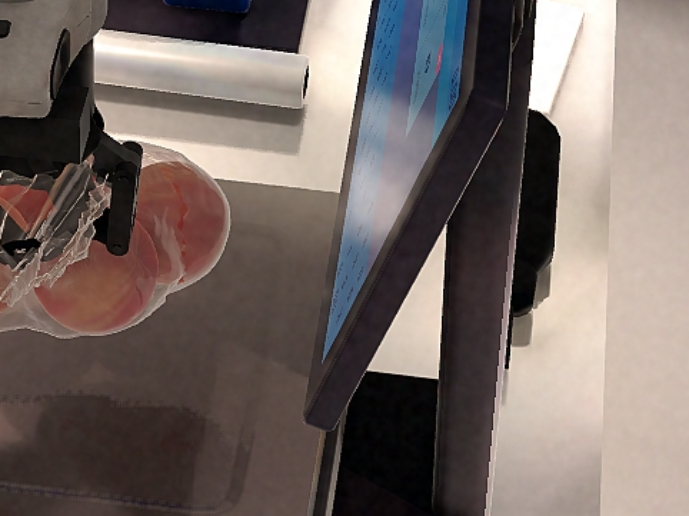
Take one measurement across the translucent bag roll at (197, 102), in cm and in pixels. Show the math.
Physical size ~ 9.3 cm
Endpoints: (192, 141), (205, 42)
Size in the image = sqrt((205 - 192)**2 + (141 - 42)**2) = 100 px
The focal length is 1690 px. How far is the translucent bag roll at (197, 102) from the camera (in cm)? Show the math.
Depth = focal length * physical size / size in the image = 1690 * 9.3 / 100 = 157.2 cm
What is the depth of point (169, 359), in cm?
114.7
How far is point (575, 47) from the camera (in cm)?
162.9
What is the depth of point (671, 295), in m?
2.517
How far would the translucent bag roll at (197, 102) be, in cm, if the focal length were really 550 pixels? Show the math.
Depth = focal length * physical size / size in the image = 550 * 9.3 / 100 = 51.1 cm
